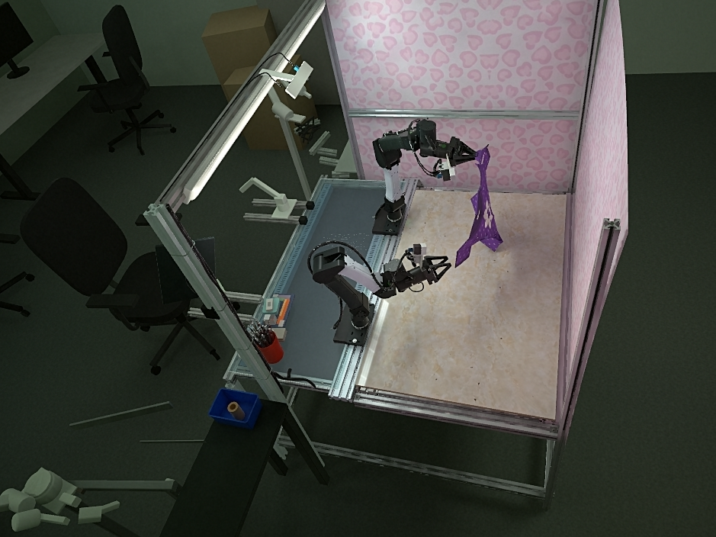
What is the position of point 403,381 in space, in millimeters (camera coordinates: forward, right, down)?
(1950, 168, 415)

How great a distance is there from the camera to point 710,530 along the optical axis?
6.919 ft

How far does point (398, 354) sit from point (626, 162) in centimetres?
112.1

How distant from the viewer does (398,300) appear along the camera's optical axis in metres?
2.21

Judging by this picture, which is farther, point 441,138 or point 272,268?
point 272,268

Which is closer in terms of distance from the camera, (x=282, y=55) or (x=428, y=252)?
(x=282, y=55)

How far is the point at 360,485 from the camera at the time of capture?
2491 millimetres

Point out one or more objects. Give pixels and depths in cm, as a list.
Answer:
- blue bin (245,400): 202.3 cm

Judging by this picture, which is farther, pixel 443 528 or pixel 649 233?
pixel 649 233

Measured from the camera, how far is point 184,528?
176.5 cm

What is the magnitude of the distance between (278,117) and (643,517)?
9.246 feet

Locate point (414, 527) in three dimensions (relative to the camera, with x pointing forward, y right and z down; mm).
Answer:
(2325, 247, 1132)

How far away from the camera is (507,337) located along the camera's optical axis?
1.99 meters

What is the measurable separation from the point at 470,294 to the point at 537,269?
296 millimetres

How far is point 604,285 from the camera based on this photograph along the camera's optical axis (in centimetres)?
114.8

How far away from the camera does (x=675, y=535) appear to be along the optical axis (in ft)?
6.96

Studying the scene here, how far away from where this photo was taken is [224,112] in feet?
5.24

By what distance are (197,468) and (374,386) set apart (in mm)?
689
